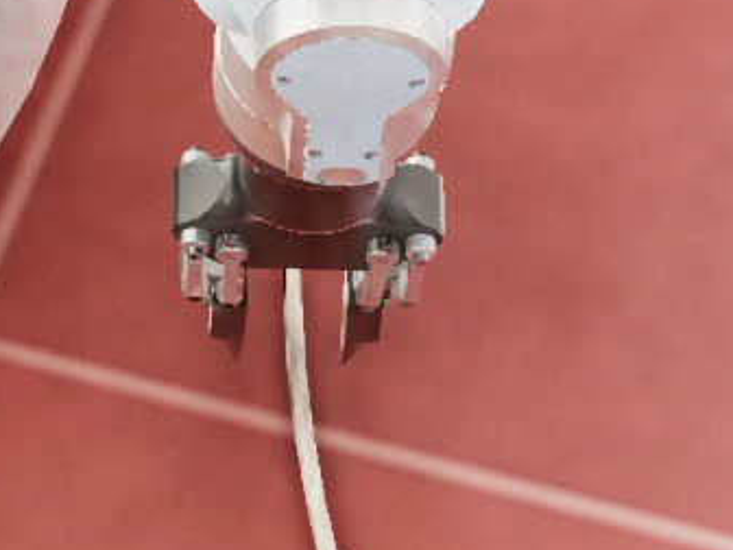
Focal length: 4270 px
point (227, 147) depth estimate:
1.63 metres.
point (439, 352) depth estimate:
1.58 metres.
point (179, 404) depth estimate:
1.56 metres.
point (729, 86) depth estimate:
1.67 metres.
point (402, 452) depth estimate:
1.55 metres.
